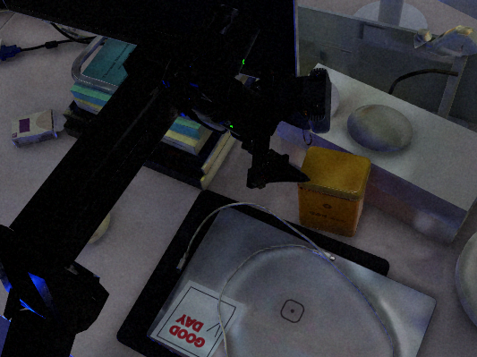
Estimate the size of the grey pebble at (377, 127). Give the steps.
Actual size ≈ 8.4 cm
Opposite edges: (347, 127), (412, 127)
Size in pixels = 412 − 347 = 65 px
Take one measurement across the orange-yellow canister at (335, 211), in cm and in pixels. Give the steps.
Actual size ≈ 9.3 cm
Opposite edges: (298, 207), (361, 214)
Size in pixels = √((361 − 298)² + (214 − 207)²) = 63 px
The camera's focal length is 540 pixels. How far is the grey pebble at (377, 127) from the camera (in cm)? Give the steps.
Depth = focal length × actual size / size in pixels = 540 × 8.4 / 65 = 69.8 cm
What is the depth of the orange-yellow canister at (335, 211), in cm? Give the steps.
Depth = focal length × actual size / size in pixels = 540 × 9.3 / 63 = 79.7 cm
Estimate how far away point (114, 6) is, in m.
0.775
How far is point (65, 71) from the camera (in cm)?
107.5
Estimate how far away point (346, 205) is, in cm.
72.2
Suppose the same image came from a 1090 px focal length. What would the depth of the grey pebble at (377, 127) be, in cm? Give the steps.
Depth = focal length × actual size / size in pixels = 1090 × 8.4 / 65 = 140.9 cm
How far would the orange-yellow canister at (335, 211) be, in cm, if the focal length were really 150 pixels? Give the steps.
Depth = focal length × actual size / size in pixels = 150 × 9.3 / 63 = 22.1 cm
